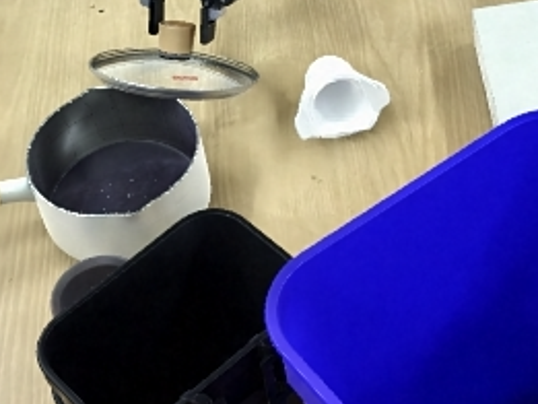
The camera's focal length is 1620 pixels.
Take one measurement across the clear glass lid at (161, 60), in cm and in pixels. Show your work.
Actual size ≈ 15.7 cm
Opposite edges: (89, 60), (238, 60)
Size in pixels = 238 − 89 = 149 px
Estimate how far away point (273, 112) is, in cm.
159.9
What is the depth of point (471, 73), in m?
1.591
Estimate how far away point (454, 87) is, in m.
1.581
